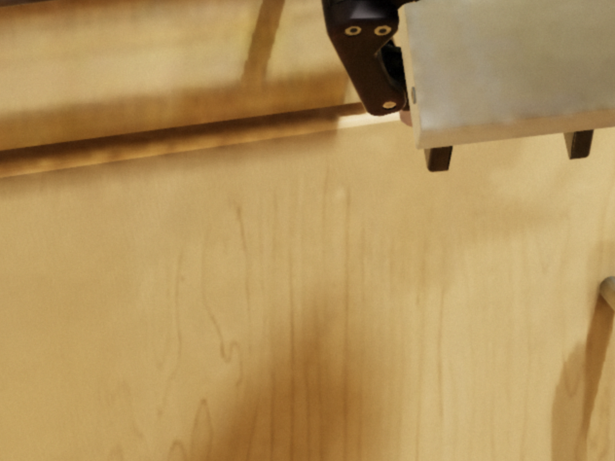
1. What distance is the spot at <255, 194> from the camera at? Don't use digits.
one thousand ninety-six millimetres
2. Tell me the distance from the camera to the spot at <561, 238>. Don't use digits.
one thousand one hundred forty-four millimetres
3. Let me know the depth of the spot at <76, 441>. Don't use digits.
one thousand one hundred twenty-one millimetres
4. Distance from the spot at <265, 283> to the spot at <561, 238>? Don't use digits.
one hundred twenty millimetres
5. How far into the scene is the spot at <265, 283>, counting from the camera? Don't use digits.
one thousand one hundred fourteen millimetres
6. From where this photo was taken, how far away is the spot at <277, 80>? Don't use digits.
one thousand eighty-one millimetres
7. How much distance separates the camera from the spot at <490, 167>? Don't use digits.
one thousand one hundred twenty-one millimetres
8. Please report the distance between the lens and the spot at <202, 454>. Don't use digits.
one thousand one hundred forty millimetres
